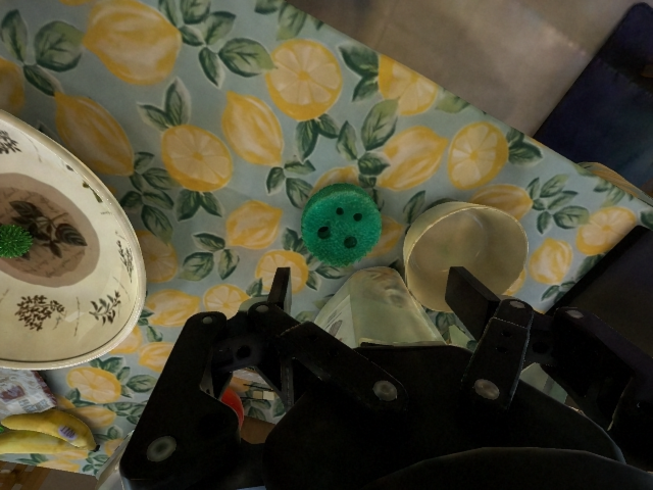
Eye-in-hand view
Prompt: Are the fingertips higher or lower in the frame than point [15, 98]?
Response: lower

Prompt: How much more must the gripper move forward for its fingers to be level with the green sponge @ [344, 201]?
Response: around 17.9 cm

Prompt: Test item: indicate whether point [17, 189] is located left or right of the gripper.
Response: left

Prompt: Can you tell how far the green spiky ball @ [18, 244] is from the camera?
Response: around 34.9 cm

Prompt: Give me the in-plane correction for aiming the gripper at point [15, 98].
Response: left: 33.6 cm and up: 10.9 cm

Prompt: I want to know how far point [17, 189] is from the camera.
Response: around 34.4 cm

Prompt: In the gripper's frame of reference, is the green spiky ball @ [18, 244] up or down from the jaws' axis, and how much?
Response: down: 4.6 cm

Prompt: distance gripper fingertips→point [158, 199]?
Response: around 30.8 cm

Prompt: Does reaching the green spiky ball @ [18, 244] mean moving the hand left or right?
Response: left

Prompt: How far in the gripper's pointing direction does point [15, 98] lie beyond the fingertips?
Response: around 20.3 cm

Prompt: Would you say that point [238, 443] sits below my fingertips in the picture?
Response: yes

